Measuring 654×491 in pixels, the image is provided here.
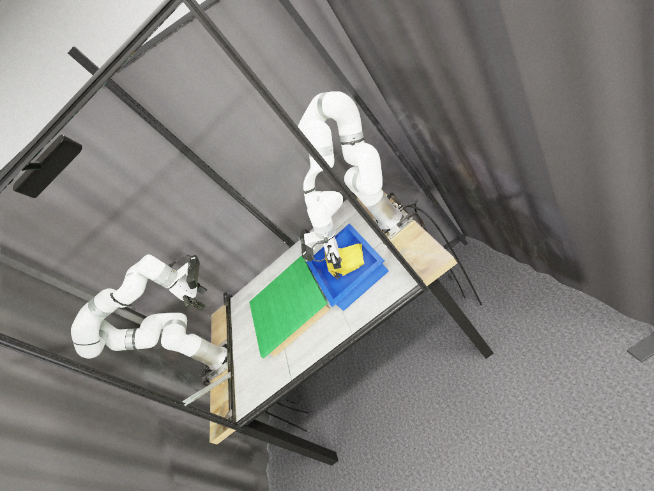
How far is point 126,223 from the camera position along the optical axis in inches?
63.69

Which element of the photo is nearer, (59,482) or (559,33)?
(559,33)

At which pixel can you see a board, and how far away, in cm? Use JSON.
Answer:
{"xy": [281, 316], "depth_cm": 145.3}

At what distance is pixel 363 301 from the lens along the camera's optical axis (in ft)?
4.31

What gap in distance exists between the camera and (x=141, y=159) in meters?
1.53

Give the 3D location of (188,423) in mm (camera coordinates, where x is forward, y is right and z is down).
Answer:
(1787, -746, 960)

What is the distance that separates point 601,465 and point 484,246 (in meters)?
1.18

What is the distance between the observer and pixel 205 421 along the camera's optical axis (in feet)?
6.16

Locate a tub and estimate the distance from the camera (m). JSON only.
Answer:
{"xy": [356, 286], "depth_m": 1.308}

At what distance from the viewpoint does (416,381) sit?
1824mm

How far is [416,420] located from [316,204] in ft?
4.13

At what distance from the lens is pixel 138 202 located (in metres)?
1.60

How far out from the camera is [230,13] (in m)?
1.31

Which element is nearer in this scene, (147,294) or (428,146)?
(428,146)

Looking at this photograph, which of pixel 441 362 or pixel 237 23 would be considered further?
pixel 441 362

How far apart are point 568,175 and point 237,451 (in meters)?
2.12

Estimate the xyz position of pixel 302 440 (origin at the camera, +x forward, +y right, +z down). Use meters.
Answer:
(1.676, -0.125, 0.988)

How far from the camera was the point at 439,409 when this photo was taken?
1.67 m

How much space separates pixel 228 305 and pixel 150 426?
672 millimetres
